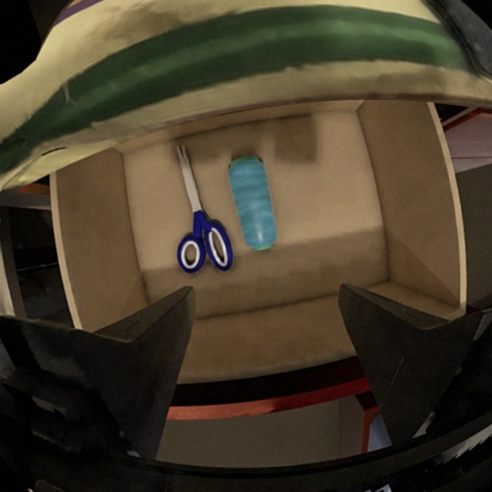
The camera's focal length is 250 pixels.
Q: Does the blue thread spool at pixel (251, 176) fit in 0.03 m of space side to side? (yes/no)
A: No
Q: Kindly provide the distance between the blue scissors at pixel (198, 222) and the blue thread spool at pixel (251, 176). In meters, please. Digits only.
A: 0.100
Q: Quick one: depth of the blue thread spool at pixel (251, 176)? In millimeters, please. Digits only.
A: 305
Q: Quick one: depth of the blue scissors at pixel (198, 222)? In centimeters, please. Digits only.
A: 34.7
